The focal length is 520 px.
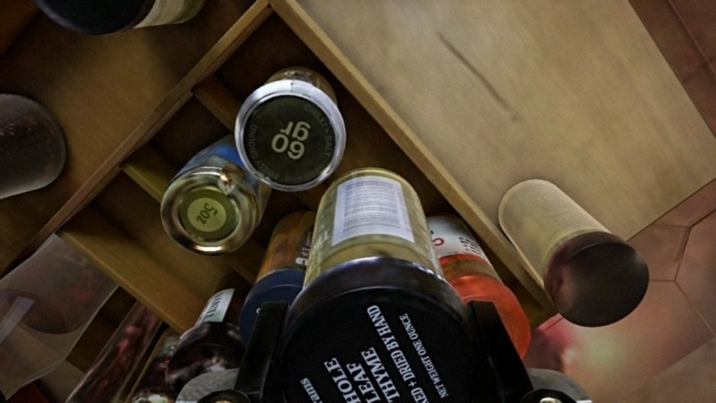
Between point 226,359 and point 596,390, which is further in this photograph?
point 596,390

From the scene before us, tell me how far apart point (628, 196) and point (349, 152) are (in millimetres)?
201

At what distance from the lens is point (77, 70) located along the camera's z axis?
31.7cm

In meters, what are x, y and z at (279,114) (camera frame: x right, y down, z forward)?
(-0.037, -0.041, 0.246)

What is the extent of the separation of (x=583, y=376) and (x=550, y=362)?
0.391 feet

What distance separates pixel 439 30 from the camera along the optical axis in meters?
0.32

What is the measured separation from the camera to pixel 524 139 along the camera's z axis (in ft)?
1.15

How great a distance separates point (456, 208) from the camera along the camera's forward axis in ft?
1.01

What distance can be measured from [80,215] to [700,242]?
5.024ft

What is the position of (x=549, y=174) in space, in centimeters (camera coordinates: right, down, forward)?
(13.3, -1.9, 35.9)

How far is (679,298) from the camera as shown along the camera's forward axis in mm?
1453

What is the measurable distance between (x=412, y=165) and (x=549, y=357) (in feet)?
4.47

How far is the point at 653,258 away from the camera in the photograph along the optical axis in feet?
4.62

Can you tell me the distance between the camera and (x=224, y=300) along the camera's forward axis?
32.9 cm

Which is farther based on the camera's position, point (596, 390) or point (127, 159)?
point (596, 390)

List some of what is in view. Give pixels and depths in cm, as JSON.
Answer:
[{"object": "jar", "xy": [593, 258], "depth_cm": 26.3}]

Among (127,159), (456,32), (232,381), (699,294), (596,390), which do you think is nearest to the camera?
(232,381)

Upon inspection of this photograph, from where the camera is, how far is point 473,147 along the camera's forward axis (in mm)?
351
